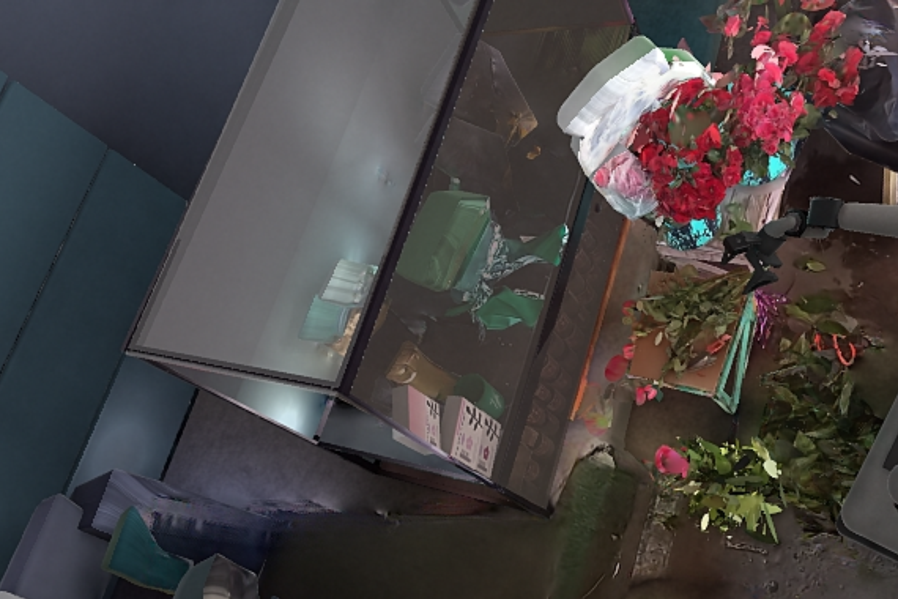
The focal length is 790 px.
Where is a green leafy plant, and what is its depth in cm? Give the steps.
Position in the image: (733, 476)
Edge pixels: (701, 527), (766, 449)
Size in pixels = √((766 − 701)² + (527 − 449)²) = 102 px
Real size ≈ 24.2 cm
Depth = focal length × real size ÷ size in pixels = 790 × 24.2 ÷ 102 = 187.4 cm
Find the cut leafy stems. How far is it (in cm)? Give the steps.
Position in the image: (670, 305)
Edge pixels: (663, 277), (716, 353)
Size in pixels = √((716 − 663)² + (353 − 277)²) = 93 px
Real size ≈ 22.3 cm
Depth = focal length × real size ÷ size in pixels = 790 × 22.3 ÷ 93 = 189.4 cm
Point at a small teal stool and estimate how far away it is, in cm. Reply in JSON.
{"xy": [712, 382], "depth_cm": 178.9}
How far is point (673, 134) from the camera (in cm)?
153.2
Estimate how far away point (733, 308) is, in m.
1.813
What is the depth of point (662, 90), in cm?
148.9
